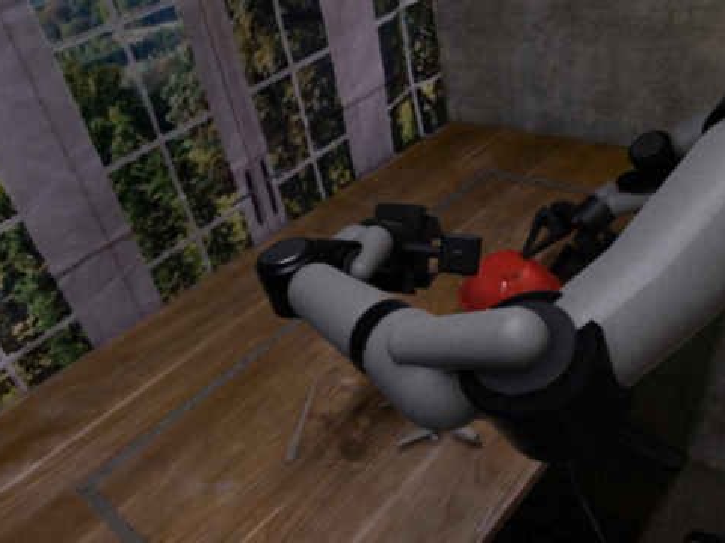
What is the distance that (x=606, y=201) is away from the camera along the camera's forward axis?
39.29 inches

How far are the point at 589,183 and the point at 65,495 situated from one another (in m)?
1.118

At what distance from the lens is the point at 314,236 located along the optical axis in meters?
1.314

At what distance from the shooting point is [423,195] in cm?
139.4

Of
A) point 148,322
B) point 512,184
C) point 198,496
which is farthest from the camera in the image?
point 512,184

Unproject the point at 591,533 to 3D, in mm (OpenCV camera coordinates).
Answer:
(576, 662, 1625)

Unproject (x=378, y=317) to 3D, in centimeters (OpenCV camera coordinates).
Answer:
(1.1, 3.3, 45.6)

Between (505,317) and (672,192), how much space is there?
0.409 feet

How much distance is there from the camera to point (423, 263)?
0.722 metres

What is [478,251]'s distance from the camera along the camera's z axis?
66.1cm

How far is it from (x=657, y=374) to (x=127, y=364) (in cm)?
135.0

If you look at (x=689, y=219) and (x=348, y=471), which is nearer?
(x=689, y=219)

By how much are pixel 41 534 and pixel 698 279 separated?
808 millimetres

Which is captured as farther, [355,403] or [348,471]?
[355,403]

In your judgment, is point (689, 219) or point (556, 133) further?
point (556, 133)

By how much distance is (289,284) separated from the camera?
57.2cm

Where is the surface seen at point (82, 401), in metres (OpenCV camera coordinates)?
(-0.448, 0.209, 0.985)

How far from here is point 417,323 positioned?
40.3 cm

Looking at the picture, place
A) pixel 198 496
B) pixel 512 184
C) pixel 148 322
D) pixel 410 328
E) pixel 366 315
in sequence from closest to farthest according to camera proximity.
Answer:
pixel 410 328 → pixel 366 315 → pixel 198 496 → pixel 148 322 → pixel 512 184

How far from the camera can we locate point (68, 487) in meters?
0.845

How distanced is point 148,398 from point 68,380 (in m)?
0.171

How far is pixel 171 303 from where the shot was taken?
1180mm

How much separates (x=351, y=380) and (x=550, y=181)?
2.259ft
